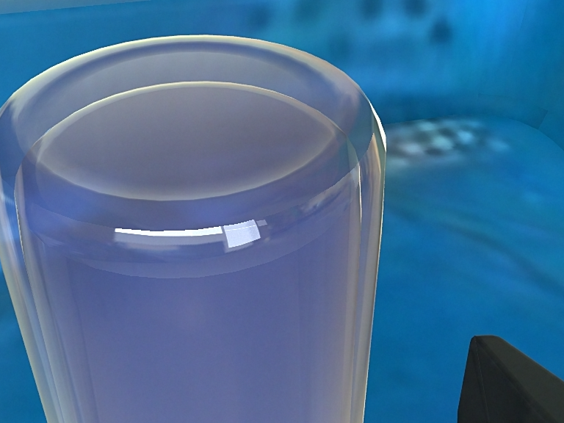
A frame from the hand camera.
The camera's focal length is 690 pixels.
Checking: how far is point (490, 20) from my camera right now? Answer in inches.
approximately 14.1 inches
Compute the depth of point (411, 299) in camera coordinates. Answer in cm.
approximately 26.2 centimeters
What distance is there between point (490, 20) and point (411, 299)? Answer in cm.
approximately 17.5 centimeters
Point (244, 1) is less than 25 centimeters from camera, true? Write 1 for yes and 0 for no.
0
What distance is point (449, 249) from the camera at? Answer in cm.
approximately 28.6 centimeters
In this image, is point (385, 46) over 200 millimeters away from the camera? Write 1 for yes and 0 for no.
1
